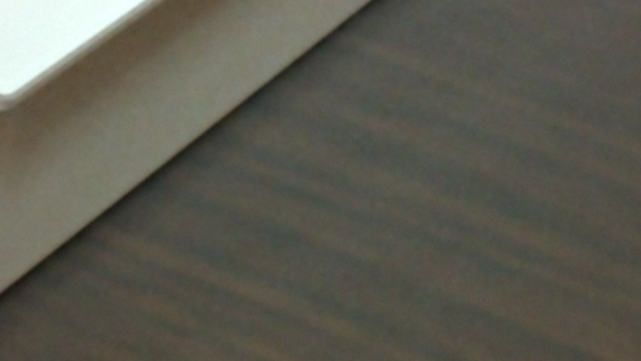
From this vantage point, how far off is pixel [534, 153]?
Answer:
16.7 inches
Is the gap between the camera and pixel [242, 198] smaller than 8 inches? (Y/N)
Answer:
N
Depth estimate for pixel [495, 235], please.
Answer:
16.3 inches
